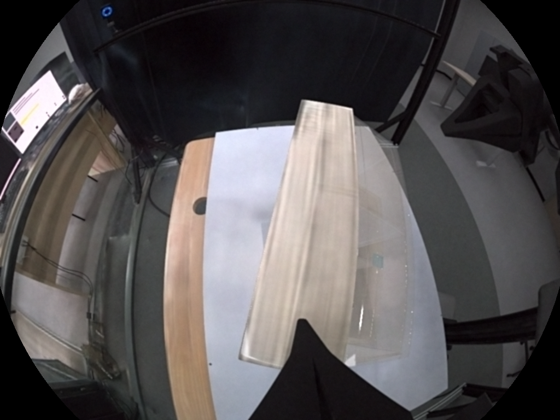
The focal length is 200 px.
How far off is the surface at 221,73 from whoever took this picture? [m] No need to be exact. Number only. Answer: 1.05
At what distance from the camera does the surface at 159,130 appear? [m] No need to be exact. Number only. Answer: 1.39
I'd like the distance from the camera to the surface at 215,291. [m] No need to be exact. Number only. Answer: 0.34
